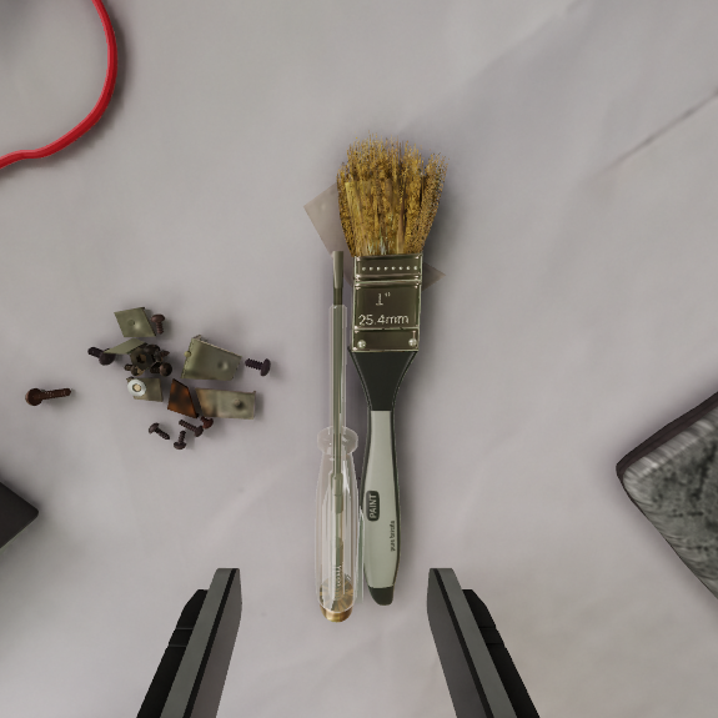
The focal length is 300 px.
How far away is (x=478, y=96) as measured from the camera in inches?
4.21

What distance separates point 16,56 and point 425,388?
0.197 m

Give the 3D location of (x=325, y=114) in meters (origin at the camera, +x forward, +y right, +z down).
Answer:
(0.102, -0.014, -0.091)

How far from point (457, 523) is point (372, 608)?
0.065m

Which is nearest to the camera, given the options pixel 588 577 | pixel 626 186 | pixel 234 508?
pixel 626 186

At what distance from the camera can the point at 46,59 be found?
8.5 centimetres

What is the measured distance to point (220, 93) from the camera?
0.313 feet

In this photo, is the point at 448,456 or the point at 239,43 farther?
the point at 448,456

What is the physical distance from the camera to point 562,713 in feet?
0.685

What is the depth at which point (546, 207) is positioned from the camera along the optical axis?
122 millimetres

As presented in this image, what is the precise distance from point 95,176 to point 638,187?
0.207 meters

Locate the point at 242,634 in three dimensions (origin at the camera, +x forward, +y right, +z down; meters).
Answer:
(0.170, -0.065, 0.143)

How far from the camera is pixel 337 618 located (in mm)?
147

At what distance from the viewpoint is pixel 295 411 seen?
135mm

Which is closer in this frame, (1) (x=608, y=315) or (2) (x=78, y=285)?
(2) (x=78, y=285)

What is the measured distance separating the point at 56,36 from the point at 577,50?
18.2 cm

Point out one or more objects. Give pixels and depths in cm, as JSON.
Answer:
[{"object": "small metal bracket", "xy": [207, 367], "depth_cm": 12.0}, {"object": "paintbrush", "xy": [386, 277], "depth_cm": 11.0}, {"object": "clear screwdriver voltage tester", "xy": [342, 568], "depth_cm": 13.9}]

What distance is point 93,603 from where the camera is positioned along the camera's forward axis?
0.155 m
